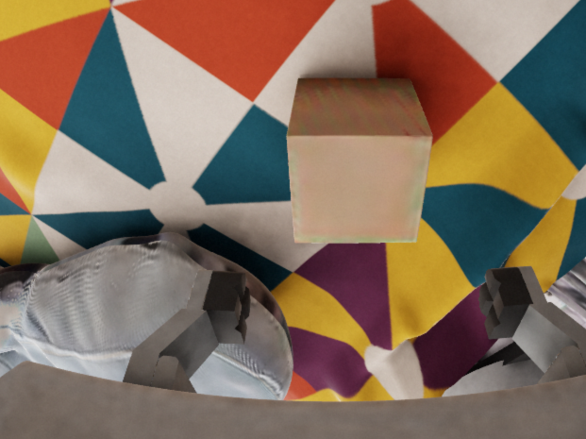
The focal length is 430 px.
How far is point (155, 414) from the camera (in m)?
0.074
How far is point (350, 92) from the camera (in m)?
0.202
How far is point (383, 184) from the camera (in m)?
0.181
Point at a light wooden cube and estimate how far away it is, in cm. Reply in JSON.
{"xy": [387, 141], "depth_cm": 17.0}
